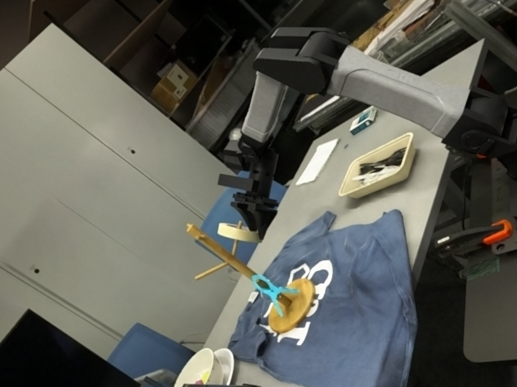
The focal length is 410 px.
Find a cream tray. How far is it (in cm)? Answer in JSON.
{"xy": [348, 187], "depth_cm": 119.0}
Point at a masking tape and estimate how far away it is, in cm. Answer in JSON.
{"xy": [224, 229], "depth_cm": 97.7}
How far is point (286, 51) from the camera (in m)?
0.649
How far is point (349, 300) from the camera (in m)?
0.909
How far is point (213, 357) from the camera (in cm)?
108.5
